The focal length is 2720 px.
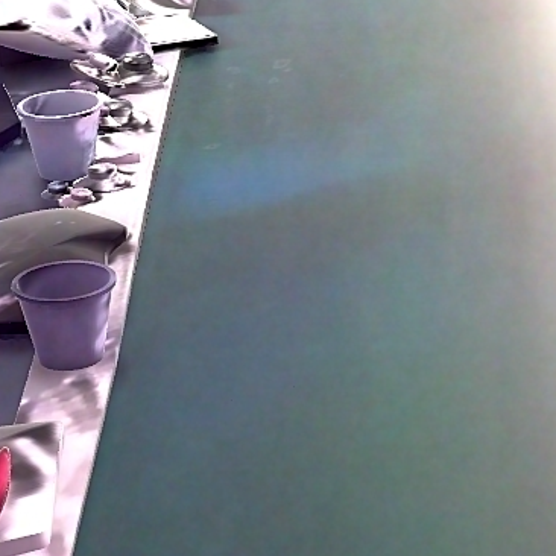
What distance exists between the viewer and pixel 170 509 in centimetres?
159.4

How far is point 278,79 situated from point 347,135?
16.3 centimetres

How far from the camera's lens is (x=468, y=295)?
186.2 centimetres

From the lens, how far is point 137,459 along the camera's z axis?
5.440ft

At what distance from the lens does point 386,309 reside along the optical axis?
1849 millimetres

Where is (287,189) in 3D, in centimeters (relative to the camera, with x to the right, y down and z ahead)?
(0.8, -6.8, 207.5)

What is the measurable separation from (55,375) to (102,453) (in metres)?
0.11

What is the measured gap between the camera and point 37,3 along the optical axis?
7.630 feet

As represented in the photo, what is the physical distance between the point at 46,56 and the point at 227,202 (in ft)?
1.32

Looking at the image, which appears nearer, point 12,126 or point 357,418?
point 357,418

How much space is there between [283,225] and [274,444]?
1.204 feet

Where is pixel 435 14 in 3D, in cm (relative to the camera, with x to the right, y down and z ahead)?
(14.3, -24.0, 247.1)

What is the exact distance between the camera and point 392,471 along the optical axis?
63.85 inches

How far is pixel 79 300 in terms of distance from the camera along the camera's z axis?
1742 mm

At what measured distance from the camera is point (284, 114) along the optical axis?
2.24 metres
